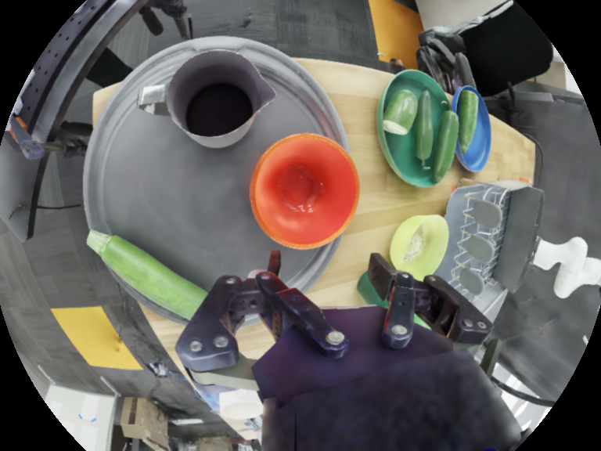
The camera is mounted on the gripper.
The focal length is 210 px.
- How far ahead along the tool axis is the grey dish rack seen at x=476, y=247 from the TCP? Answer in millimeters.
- 78 mm
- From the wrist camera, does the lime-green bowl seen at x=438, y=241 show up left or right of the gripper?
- Right
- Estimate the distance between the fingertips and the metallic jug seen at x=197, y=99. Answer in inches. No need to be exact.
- 8 in
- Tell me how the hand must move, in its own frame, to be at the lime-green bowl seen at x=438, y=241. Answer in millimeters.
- 232 mm right, 48 mm down and 137 mm forward
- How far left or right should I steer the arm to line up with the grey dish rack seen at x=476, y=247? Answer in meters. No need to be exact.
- 0.27 m right
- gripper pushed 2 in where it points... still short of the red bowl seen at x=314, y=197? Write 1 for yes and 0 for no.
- 1
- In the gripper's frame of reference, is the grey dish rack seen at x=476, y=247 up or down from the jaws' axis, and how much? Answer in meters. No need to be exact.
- 0.04 m down
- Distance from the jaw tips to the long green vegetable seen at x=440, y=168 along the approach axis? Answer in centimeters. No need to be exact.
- 13 cm
